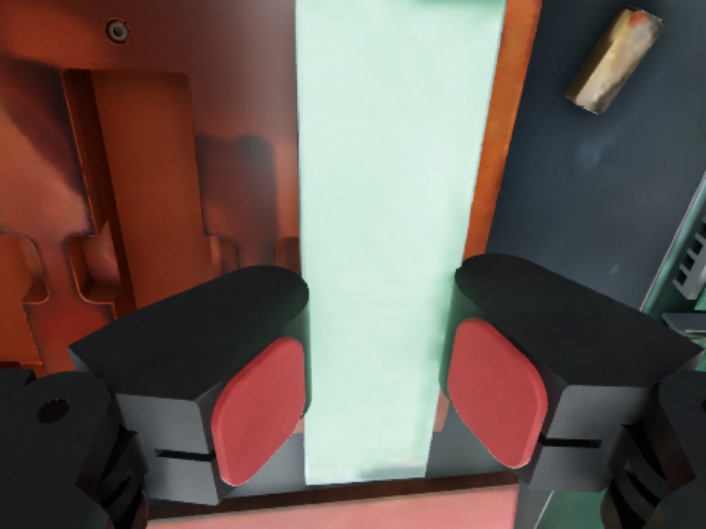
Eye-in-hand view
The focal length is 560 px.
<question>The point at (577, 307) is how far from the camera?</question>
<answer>13.9 cm</answer>
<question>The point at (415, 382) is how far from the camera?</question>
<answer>17.4 cm</answer>
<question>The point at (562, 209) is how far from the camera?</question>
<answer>27.1 cm</answer>
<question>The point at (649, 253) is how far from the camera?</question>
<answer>29.0 cm</answer>
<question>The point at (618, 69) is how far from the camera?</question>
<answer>22.5 cm</answer>
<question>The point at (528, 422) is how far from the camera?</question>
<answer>12.9 cm</answer>
